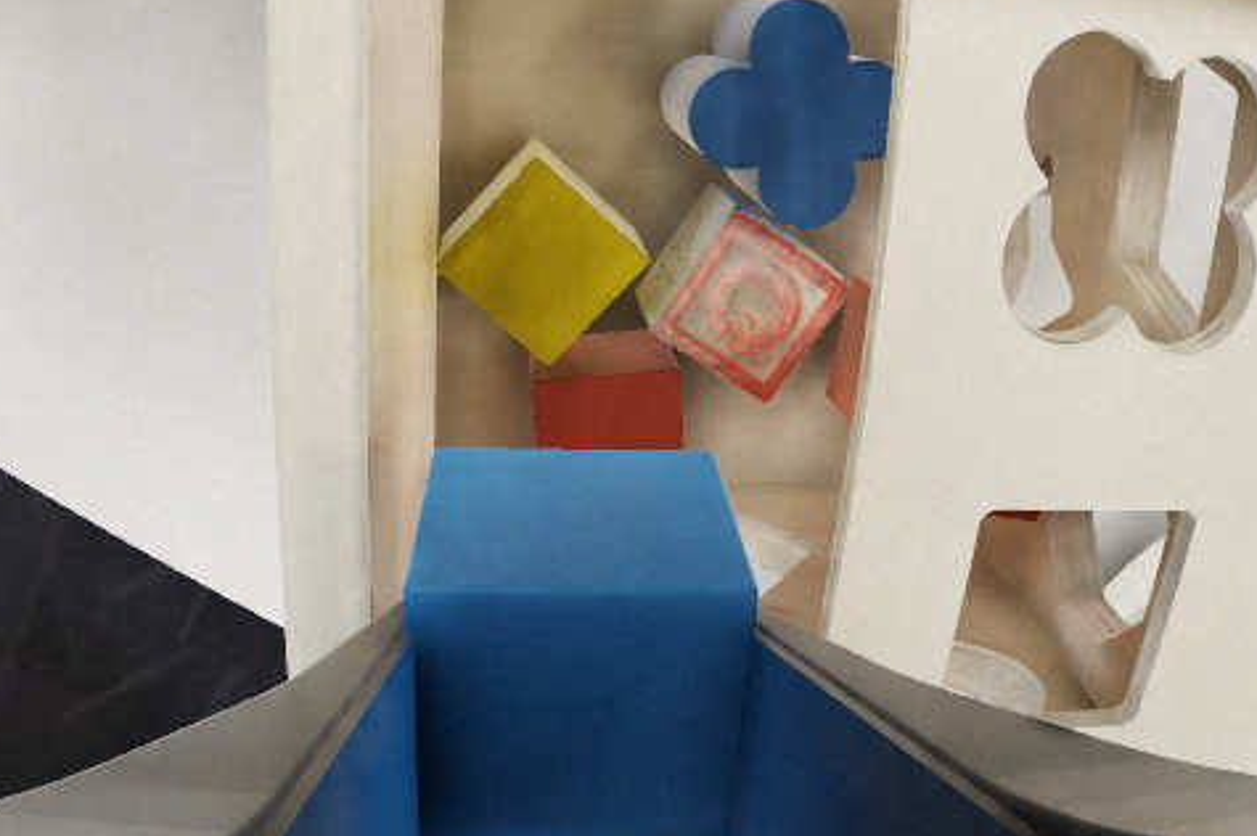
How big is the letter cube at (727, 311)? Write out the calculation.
True size ≈ 3.2 cm
Edges: (695, 359), (784, 230)
Size in pixels = √((784 - 695)² + (359 - 230)²) = 157 px
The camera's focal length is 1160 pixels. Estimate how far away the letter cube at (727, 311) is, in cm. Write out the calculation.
Distance = focal length · true size / size in pixels = 1160 · 3.2 / 157 = 23.6 cm
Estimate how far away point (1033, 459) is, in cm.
13.9
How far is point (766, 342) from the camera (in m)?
0.225
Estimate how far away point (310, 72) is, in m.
0.113
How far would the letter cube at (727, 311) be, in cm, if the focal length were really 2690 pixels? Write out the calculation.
Distance = focal length · true size / size in pixels = 2690 · 3.2 / 157 = 54.8 cm
